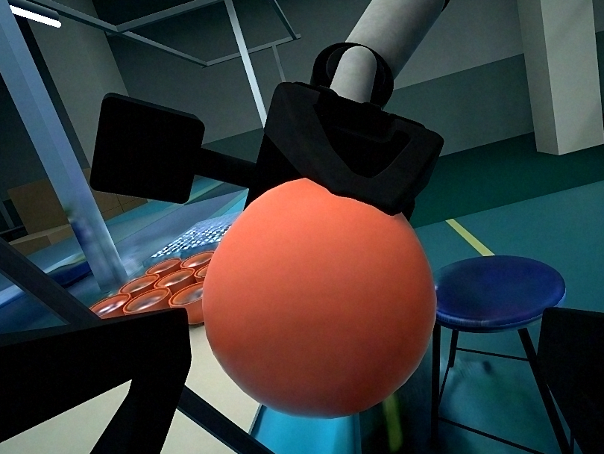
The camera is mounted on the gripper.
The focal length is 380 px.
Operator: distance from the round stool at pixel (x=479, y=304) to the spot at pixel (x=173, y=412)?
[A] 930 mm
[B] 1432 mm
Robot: A
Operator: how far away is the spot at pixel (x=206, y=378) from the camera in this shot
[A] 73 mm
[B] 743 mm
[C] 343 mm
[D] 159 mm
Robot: C
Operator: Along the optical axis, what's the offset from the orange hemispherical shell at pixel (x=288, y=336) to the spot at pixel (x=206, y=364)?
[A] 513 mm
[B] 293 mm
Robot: B
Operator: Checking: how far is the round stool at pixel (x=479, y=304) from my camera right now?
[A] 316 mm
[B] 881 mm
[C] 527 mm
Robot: B
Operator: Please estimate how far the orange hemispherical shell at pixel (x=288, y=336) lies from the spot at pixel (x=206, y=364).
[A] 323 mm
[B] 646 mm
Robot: A
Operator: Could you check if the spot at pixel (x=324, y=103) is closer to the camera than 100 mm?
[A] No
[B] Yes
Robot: A
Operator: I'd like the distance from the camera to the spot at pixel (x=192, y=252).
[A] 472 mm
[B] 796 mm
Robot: B
